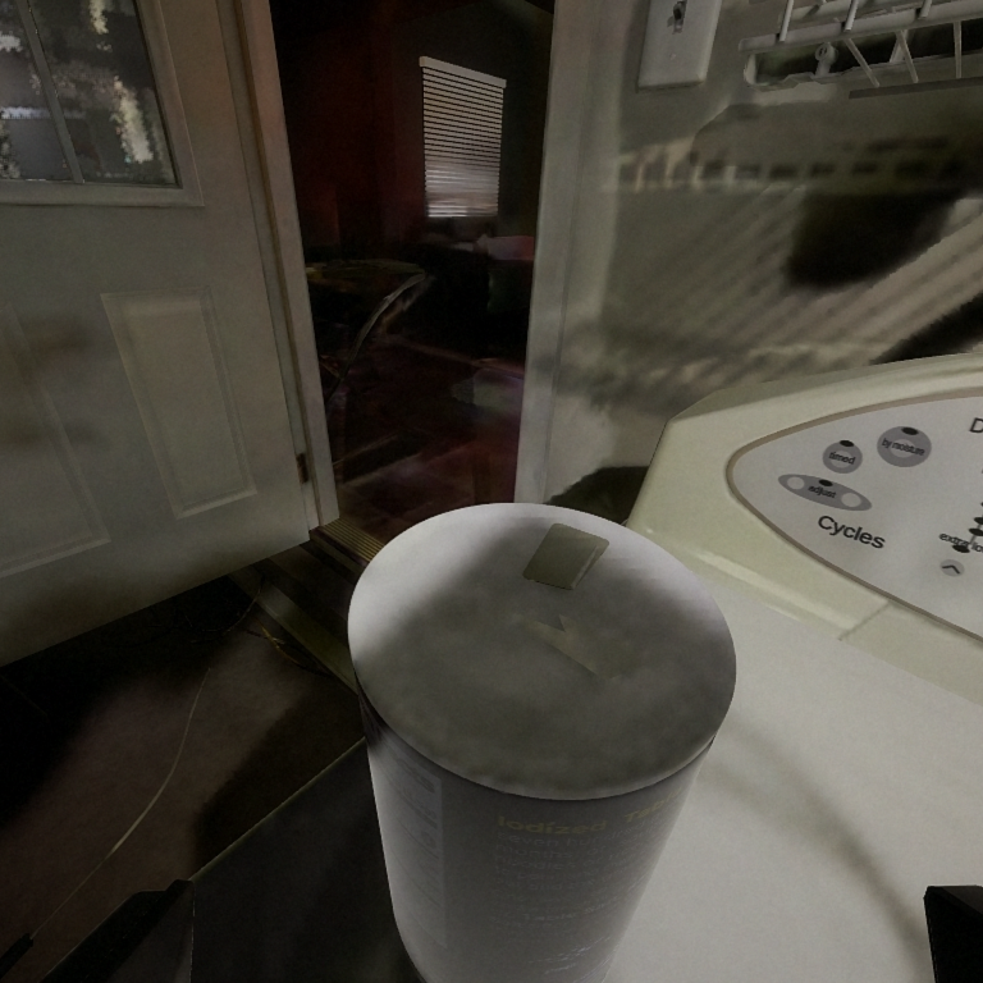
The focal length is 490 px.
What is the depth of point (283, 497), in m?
1.43
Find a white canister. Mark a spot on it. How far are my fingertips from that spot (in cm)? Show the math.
Where the fingertips would meet: pixel (538, 897), depth ≈ 7.1 cm
White canister: pixel (531, 818), depth ≈ 8.2 cm
Forward = object depth - fingertip depth = 8.2 - 7.1 = 1.1 cm
Right of the fingertips ≈ 0.1 cm
Down from the fingertips ≈ -0.4 cm
Straight-line distance = √(forward² + right² + down²) = √(1.1² + 0.1² + (-0.4)²) = 1.2 cm
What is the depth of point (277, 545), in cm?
148.4
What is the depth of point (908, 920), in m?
0.17
